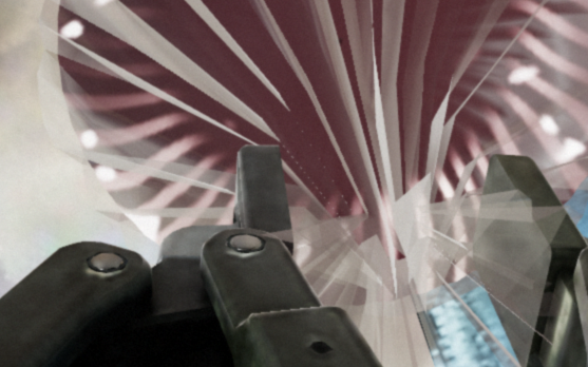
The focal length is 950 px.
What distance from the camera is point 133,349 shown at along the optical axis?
11.8 centimetres

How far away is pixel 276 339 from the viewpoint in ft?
0.323

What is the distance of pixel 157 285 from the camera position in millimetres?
126

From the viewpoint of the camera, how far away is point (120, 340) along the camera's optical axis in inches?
4.60

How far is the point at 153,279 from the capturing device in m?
0.127

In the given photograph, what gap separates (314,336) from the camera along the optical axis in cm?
9.9

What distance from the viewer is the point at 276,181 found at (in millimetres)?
151

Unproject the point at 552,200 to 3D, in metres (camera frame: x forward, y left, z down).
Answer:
(0.153, -0.040, 0.003)

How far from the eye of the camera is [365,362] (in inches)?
3.78

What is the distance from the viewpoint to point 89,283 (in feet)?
0.374
